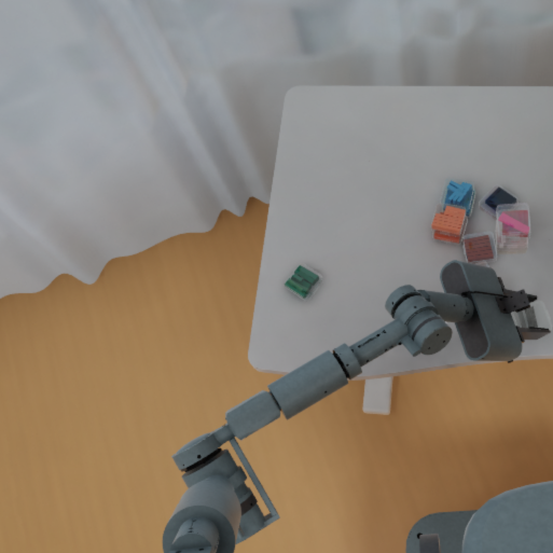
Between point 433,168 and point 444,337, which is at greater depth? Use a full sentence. Comparing point 444,337 and point 433,168, the more distant object is point 433,168.
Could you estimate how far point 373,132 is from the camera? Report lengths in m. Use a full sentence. The image puts point 373,132 at a depth of 1.596 metres.
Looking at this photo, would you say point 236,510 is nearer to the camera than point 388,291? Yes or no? yes
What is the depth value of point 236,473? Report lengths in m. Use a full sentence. From the viewpoint of this photo, point 236,473 is 1.053 metres away.
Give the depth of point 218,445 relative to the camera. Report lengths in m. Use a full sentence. Point 218,445 appears at a camera distance of 1.060 metres.
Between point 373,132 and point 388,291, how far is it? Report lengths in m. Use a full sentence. The distance separating point 388,291 and point 373,132 is roughly 0.337 metres.
